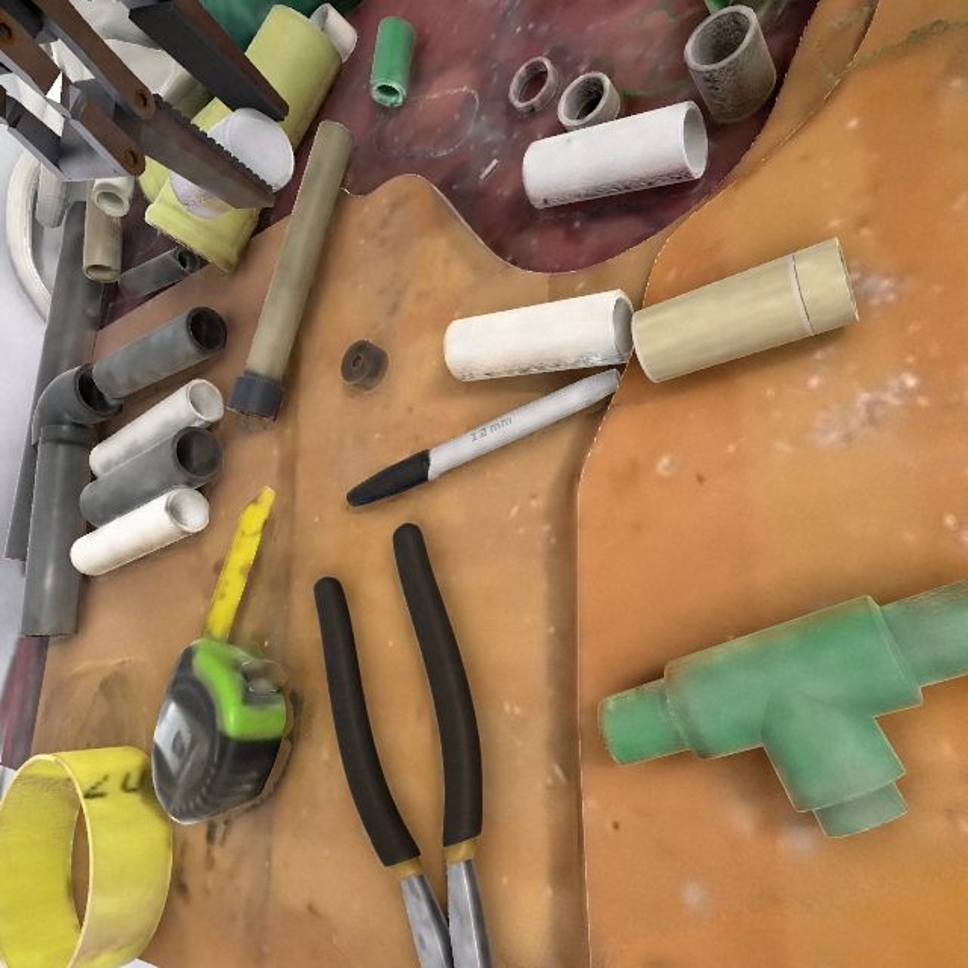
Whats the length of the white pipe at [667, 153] around 73 millimetres
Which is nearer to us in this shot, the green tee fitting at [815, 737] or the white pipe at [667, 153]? the green tee fitting
